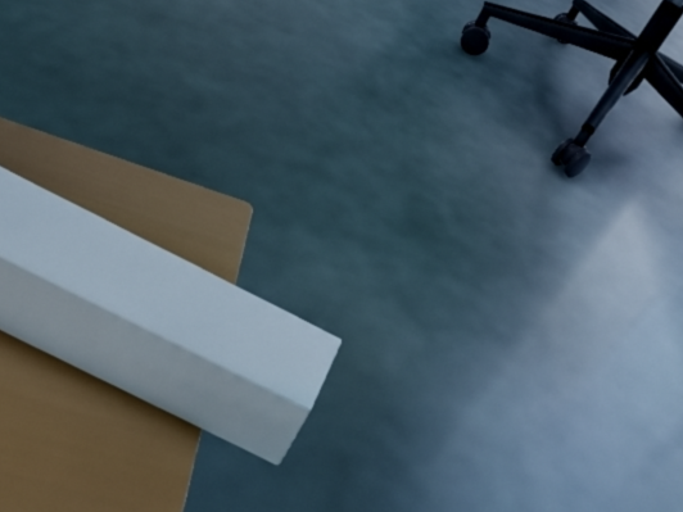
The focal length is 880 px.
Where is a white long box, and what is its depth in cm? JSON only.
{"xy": [247, 370], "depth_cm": 30.2}
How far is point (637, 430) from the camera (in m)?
1.226
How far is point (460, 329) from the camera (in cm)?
121.9
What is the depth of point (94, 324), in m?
0.300
